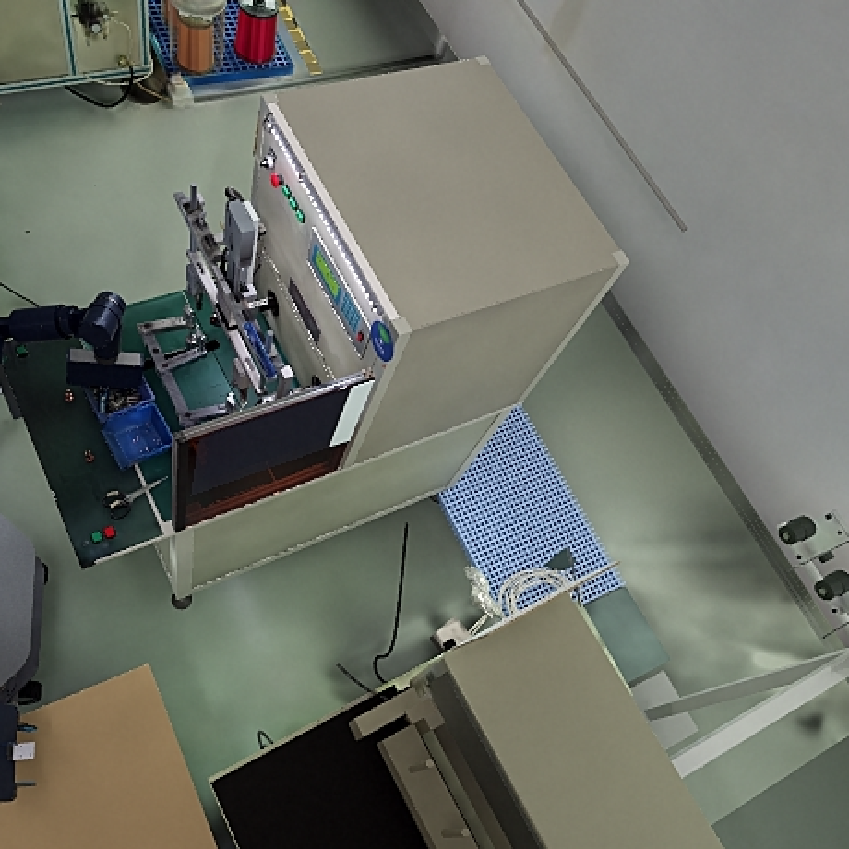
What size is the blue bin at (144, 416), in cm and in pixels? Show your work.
Actual span ≈ 14.4 cm
Opposite edges: (109, 447), (165, 423)
Apparent span = √((165 − 109)² + (447 − 423)²) = 61 px
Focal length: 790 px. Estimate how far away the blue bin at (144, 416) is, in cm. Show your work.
Depth = focal length × actual span ÷ apparent span = 790 × 14.4 ÷ 61 = 186.5 cm
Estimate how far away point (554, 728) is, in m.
1.55
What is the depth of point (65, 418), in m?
1.90
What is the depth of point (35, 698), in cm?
219.2
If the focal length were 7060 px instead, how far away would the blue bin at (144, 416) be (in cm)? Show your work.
Depth = focal length × actual span ÷ apparent span = 7060 × 14.4 ÷ 61 = 1666.6 cm
